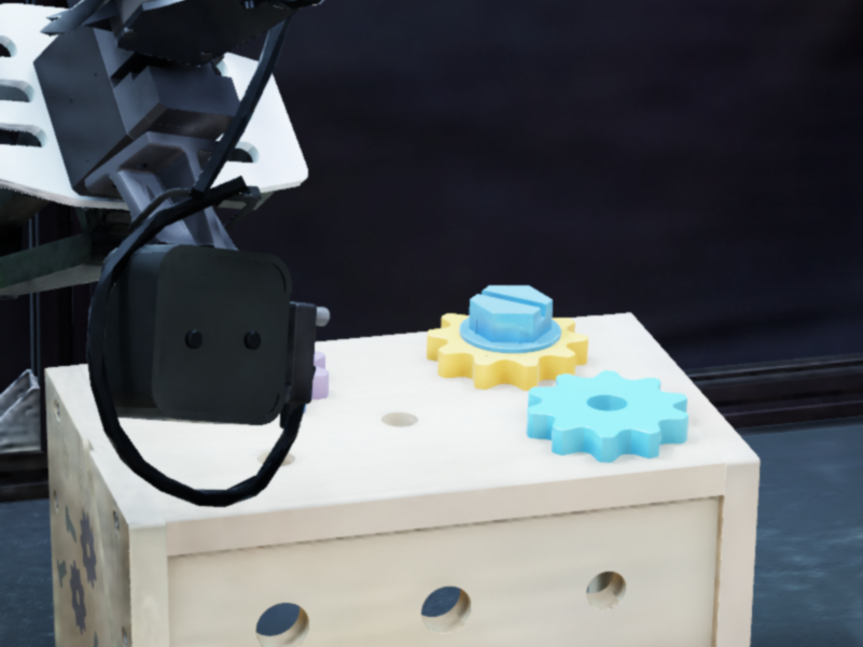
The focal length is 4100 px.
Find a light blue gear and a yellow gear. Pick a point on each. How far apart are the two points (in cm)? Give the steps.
Light blue gear: at (580, 416), depth ≈ 130.7 cm
Yellow gear: at (439, 345), depth ≈ 136.4 cm
Gap across the image ≈ 5.2 cm
Depth gap = 136.4 - 130.7 = 5.7 cm
Distance = √(gap across the image² + depth gap²) = √(5.2² + 5.7²) = 7.7 cm
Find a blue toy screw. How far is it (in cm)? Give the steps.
Pixel: (513, 323)
Edge pixels: (465, 319), (551, 319)
Span in pixels = 551 - 465 = 86 px
Actual span ≈ 3.0 cm
Distance from the camera = focal length × actual span / span in pixels = 4100 × 3.0 / 86 = 143.0 cm
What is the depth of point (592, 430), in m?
1.298
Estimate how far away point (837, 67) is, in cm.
162.4
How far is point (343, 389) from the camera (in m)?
1.344
